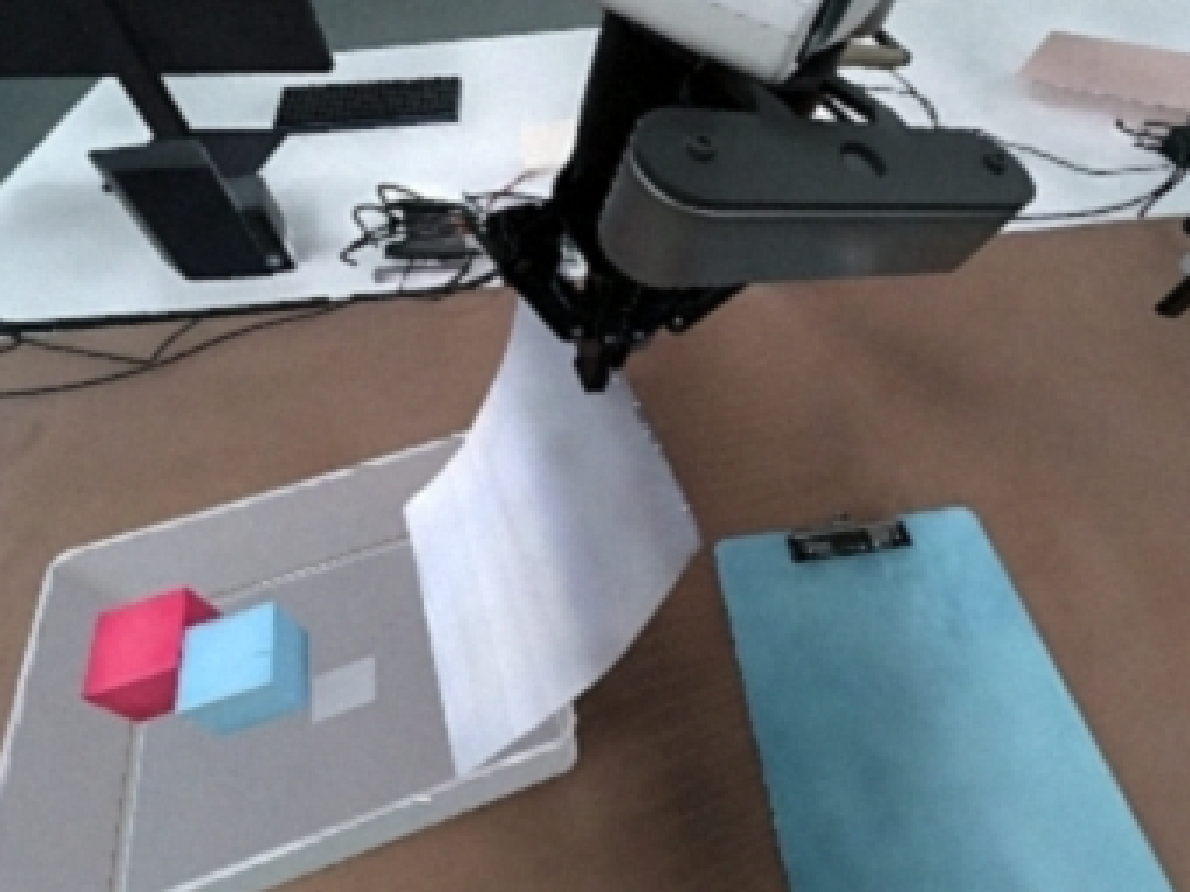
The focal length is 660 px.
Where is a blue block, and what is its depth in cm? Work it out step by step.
Position in the image: (215, 680)
Edges: (224, 615), (257, 723)
Apparent size = √((257 - 224)² + (723 - 615)²) = 113 px
Actual size ≈ 8.0 cm
Distance from the camera = focal length × actual size / apparent size = 660 × 8.0 / 113 = 46.7 cm
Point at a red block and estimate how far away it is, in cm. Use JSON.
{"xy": [113, 676], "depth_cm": 44.6}
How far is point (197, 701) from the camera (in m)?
0.435
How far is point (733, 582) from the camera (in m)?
0.531
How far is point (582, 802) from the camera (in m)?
0.441
